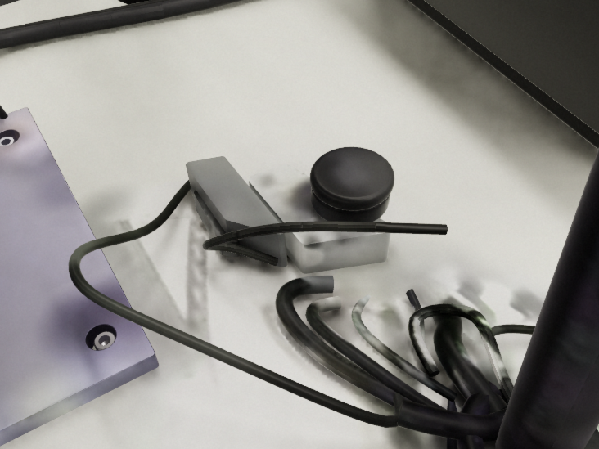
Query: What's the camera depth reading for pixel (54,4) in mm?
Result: 667
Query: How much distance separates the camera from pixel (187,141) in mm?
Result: 541
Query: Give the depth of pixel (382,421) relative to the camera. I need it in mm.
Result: 364
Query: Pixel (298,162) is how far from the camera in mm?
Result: 524
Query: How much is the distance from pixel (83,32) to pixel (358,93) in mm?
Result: 253
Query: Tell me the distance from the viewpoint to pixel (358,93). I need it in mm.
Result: 573
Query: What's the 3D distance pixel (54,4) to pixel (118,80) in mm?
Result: 140
